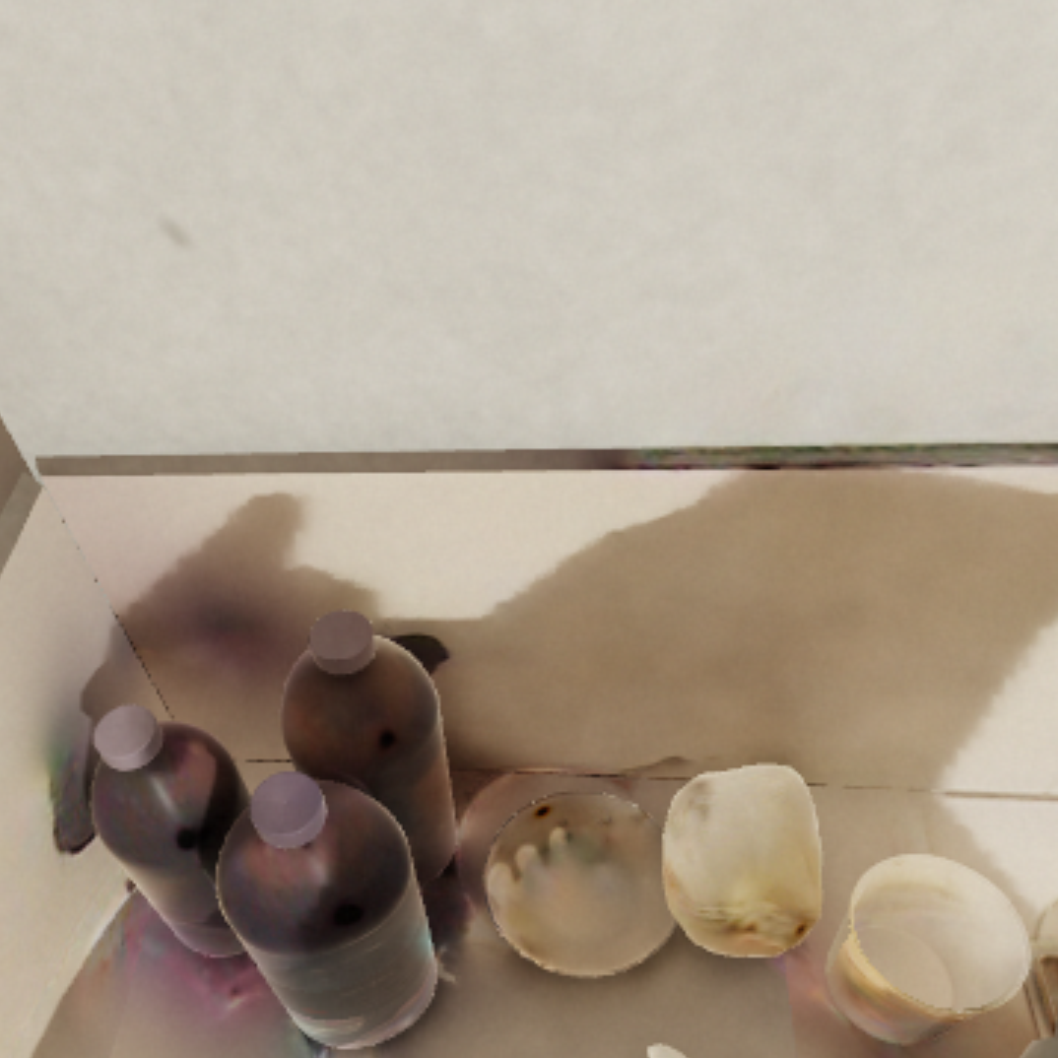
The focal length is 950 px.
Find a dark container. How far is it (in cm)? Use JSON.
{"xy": [373, 982], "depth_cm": 69.2}
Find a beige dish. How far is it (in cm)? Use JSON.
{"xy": [592, 882], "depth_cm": 86.4}
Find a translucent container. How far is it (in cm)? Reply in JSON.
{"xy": [964, 953], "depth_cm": 75.3}
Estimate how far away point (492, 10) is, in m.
0.425
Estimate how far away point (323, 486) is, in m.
0.664
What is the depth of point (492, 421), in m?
0.609
